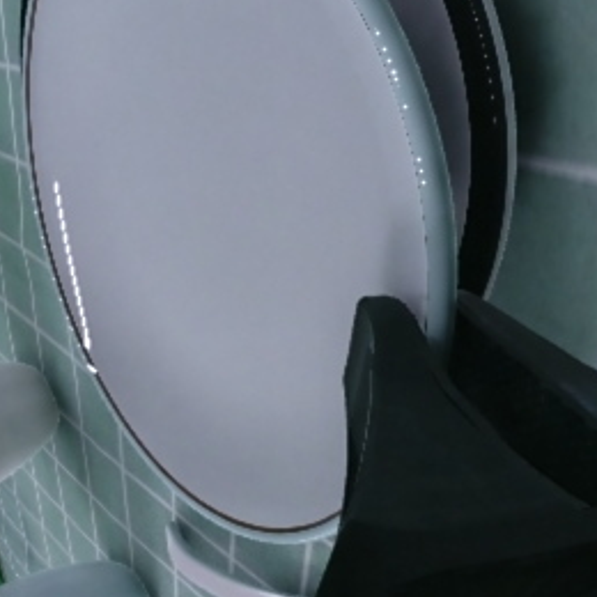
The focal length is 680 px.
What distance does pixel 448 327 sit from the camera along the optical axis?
10.4 centimetres

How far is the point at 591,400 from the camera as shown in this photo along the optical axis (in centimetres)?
8.1

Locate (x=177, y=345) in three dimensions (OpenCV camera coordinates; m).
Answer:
(-0.036, 0.015, 0.204)

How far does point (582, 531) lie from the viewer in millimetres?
52

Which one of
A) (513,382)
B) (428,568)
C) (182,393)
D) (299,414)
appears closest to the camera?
(428,568)

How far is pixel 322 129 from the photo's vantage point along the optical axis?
0.13 m

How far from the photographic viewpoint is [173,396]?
0.686ft

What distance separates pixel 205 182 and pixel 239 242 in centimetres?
1.8

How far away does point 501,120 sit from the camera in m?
0.11

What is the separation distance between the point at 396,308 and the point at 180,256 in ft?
0.30

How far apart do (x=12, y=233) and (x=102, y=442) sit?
0.386 ft

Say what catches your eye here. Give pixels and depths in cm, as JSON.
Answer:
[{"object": "plain white plate", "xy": [203, 304], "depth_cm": 18.5}, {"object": "white cup", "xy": [3, 398], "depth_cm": 32.0}]

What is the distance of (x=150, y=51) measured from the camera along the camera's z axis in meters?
0.17

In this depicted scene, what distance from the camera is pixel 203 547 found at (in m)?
0.29

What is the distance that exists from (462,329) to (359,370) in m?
0.02

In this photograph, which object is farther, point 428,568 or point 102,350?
point 102,350

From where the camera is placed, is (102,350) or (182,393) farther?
(102,350)

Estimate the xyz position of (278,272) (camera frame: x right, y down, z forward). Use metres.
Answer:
(-0.004, -0.006, 0.154)
